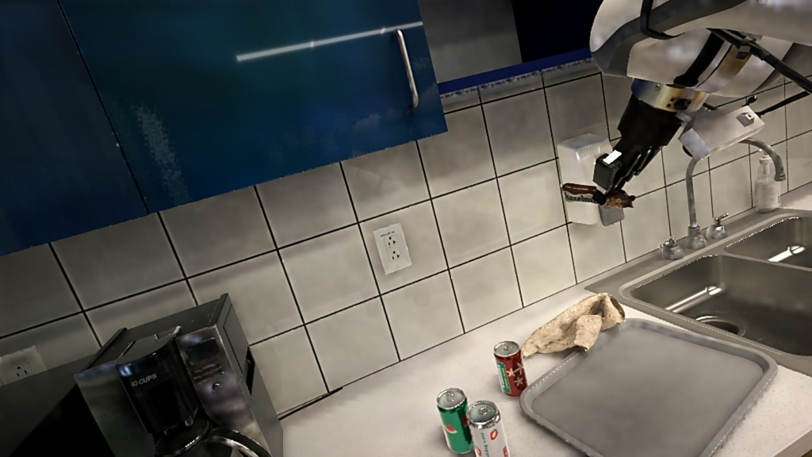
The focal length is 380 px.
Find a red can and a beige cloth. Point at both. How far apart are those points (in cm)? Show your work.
Red can: at (517, 380), depth ≈ 79.7 cm
Beige cloth: at (545, 340), depth ≈ 94.5 cm
Difference in the image plane ≈ 11.9 cm
Depth difference = 94.5 - 79.7 = 14.8 cm
Total distance = √(difference in the image plane² + depth difference²) = √(11.9² + 14.8²) = 19.0 cm
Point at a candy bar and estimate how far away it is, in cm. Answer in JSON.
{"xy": [568, 191], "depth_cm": 68.6}
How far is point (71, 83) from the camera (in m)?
0.45
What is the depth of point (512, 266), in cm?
112.2
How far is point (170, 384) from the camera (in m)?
0.61
